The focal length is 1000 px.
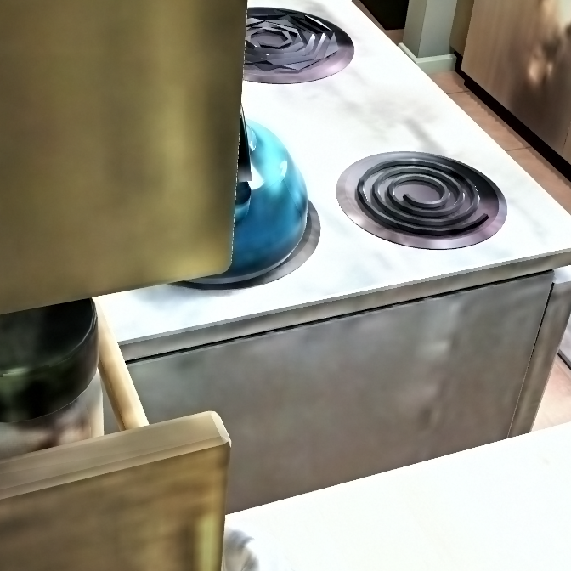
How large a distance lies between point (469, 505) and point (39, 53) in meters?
0.67

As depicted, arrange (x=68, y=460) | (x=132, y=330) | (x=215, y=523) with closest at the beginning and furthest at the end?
(x=68, y=460), (x=215, y=523), (x=132, y=330)

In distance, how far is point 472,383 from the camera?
1132mm

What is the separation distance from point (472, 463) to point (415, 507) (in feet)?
0.23

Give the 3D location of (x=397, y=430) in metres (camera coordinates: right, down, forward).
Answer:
(0.126, 0.163, 1.131)

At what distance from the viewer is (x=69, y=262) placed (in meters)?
0.20

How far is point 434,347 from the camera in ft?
3.51

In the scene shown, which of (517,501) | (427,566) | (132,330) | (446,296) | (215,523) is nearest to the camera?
(215,523)

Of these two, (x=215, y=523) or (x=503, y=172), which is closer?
(x=215, y=523)

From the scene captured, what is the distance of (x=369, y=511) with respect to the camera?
77.0cm

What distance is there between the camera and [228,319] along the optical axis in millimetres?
929

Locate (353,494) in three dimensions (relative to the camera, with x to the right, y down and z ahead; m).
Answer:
(0.053, 0.162, 0.781)

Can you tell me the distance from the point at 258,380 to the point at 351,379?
109 mm

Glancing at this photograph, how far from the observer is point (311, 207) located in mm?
1071

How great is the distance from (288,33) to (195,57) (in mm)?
1243

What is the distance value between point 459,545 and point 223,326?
0.992 ft

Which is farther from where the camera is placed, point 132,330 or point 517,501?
point 132,330

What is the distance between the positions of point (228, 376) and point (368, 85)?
1.657 feet

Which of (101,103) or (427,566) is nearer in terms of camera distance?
(101,103)

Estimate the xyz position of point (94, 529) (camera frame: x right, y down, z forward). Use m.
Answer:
(-0.049, 0.063, 0.259)

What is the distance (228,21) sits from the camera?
0.18 metres

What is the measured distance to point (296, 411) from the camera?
1.04m

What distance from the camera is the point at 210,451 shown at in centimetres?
25.9
